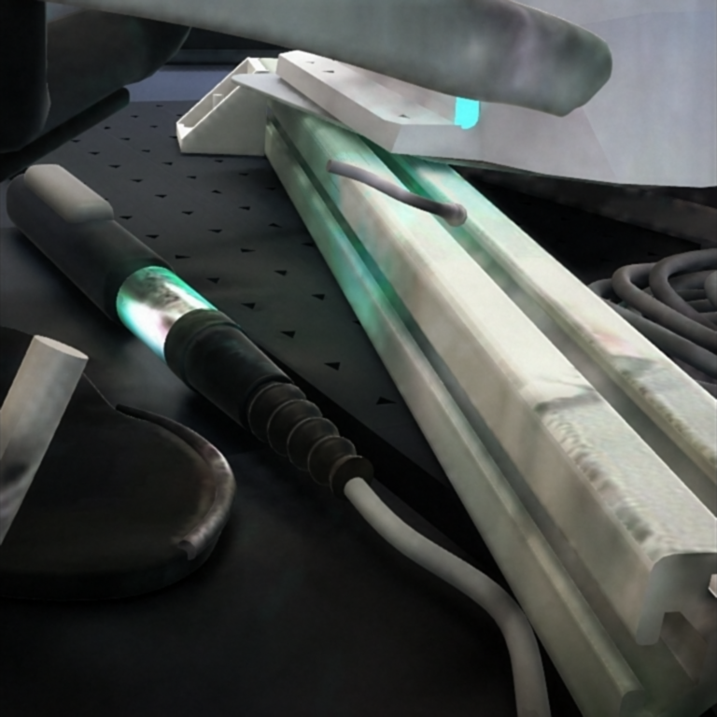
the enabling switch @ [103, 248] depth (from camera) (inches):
14.4
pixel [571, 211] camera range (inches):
19.8
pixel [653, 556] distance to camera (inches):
6.5
